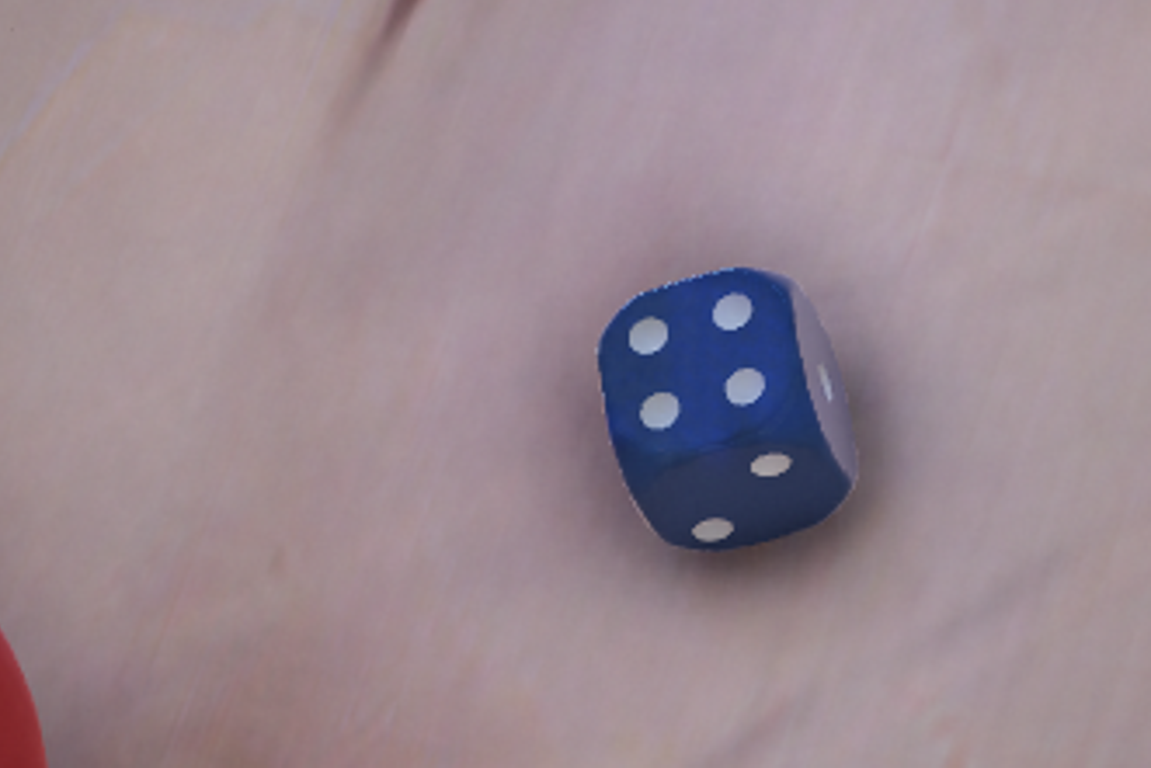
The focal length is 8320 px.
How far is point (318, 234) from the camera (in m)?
0.585
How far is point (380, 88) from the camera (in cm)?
59.0
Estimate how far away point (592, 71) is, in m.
0.584
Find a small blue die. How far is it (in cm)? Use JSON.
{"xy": [738, 474], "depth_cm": 55.1}
